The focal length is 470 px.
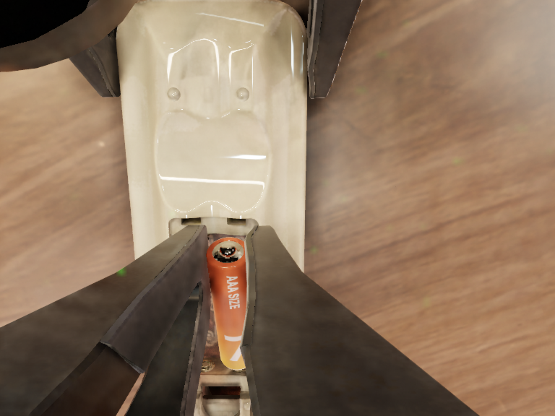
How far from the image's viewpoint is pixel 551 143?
140 millimetres

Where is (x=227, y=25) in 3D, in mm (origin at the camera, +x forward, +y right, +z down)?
(113, -12, -44)

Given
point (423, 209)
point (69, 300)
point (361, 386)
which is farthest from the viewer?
point (423, 209)

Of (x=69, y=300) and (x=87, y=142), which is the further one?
(x=87, y=142)

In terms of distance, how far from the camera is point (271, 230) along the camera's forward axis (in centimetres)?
10.5

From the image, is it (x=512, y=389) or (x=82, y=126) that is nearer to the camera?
(x=82, y=126)

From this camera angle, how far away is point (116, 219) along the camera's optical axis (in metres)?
0.149

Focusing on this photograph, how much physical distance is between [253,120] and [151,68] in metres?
0.028

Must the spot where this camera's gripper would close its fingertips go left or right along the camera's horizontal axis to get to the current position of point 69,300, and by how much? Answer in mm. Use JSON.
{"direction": "left", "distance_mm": 18}

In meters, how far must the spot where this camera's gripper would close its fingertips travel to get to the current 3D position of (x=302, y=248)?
0.028

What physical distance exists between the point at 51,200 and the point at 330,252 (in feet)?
0.295

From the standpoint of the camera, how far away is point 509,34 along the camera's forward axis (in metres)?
0.131

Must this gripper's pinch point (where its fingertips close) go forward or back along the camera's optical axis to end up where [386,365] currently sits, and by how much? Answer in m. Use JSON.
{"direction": "back", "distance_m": 0.065}

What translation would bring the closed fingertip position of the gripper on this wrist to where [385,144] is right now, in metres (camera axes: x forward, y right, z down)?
(0.027, 0.044, -0.029)

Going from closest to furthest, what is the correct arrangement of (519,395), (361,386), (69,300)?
(361,386) → (69,300) → (519,395)

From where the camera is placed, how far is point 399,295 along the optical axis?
15.6 centimetres

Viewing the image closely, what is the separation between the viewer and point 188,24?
11.3cm

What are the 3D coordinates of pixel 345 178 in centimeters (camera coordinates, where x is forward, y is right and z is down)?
(14.4, 2.1, -0.9)

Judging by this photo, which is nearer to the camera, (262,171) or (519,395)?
(262,171)

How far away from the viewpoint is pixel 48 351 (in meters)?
0.051

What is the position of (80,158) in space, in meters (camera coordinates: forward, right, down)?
(0.144, -0.060, -0.015)

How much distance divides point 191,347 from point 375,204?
75mm

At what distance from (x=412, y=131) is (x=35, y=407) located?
0.402ft

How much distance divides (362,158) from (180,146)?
0.180ft

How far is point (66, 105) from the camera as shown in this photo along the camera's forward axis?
0.456 feet

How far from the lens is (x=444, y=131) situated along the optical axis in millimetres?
139

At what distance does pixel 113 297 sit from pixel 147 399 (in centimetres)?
3.5
